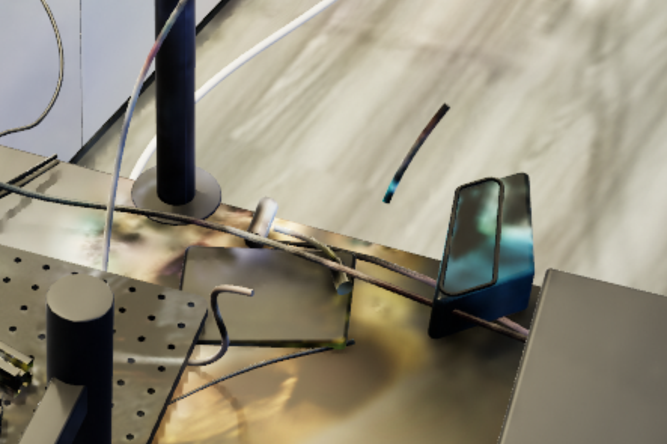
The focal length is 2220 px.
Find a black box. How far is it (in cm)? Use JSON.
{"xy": [499, 225], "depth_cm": 184.2}
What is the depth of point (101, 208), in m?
1.892
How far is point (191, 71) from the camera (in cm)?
184.6
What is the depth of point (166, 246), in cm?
189.3
